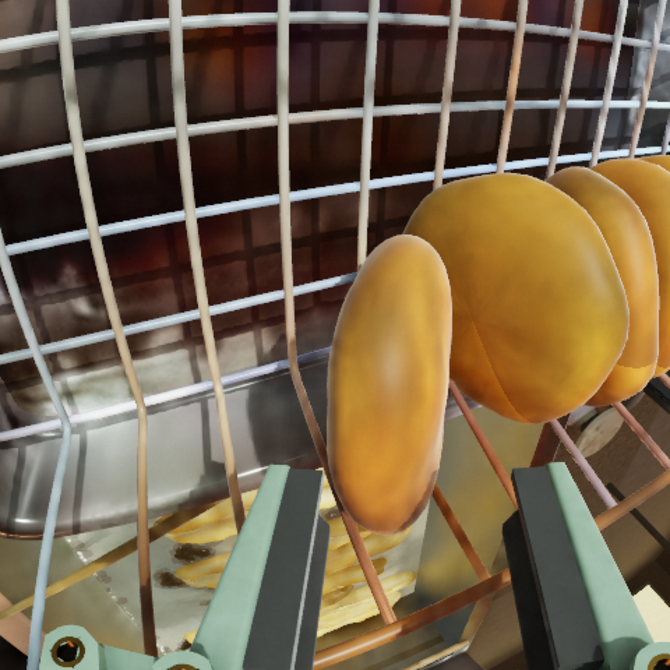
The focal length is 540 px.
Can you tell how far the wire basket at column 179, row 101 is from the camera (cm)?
Around 12.7 cm.

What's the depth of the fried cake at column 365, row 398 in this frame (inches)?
Around 4.7 in.

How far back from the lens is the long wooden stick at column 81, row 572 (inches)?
Around 12.4 in.

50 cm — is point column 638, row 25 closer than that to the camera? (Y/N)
Y.

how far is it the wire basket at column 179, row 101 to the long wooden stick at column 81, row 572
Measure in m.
Around 0.317 m.

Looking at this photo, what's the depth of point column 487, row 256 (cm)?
Around 15.5 cm.

